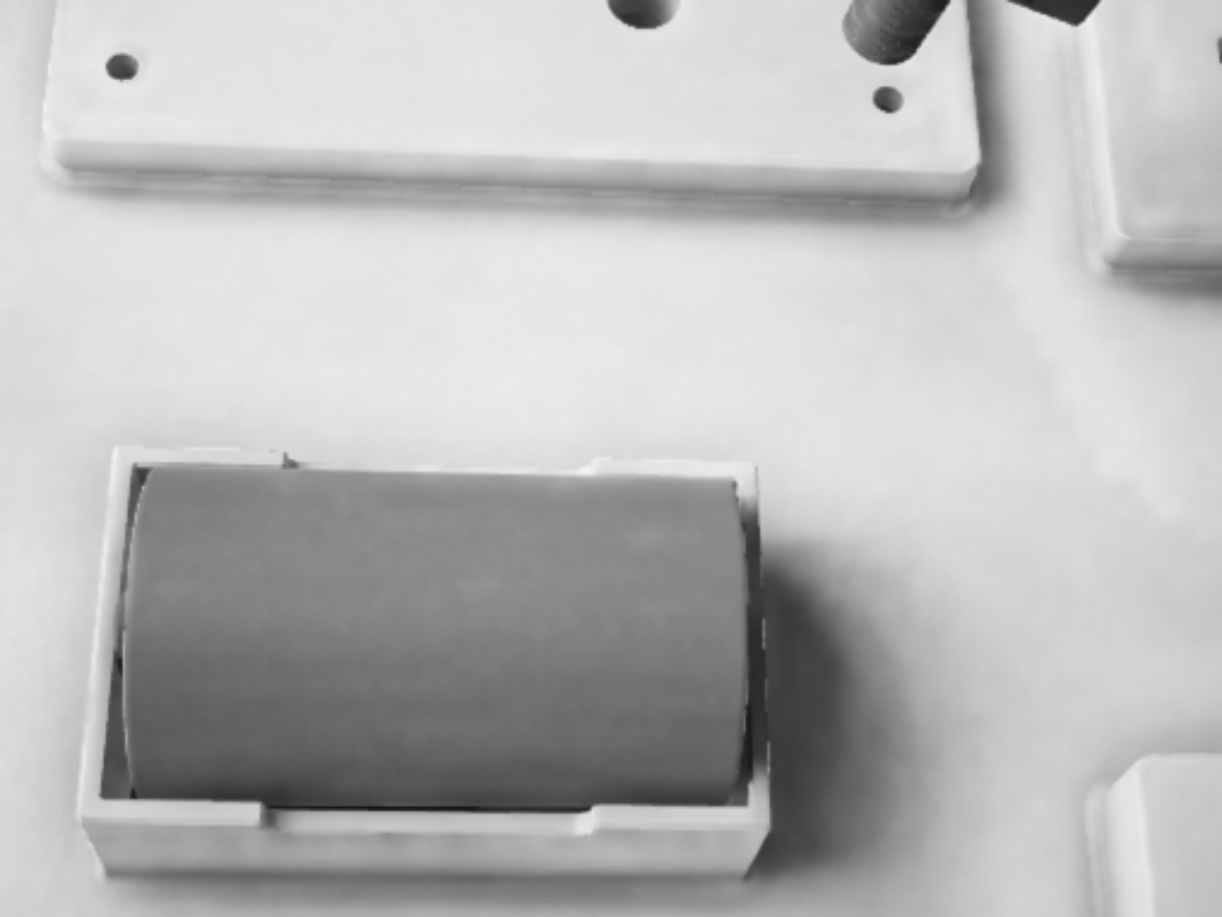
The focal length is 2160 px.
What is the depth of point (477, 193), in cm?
25.8
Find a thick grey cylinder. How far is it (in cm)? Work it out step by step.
Position in the image: (629, 593)
Opposite edges: (113, 636), (747, 636)
Size in the image = 747 - 113 = 634 px
Actual size ~ 5.8 cm
Depth = focal length * actual size / size in the image = 2160 * 5.8 / 634 = 19.8 cm
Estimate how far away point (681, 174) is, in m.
0.26
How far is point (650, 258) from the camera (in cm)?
25.7
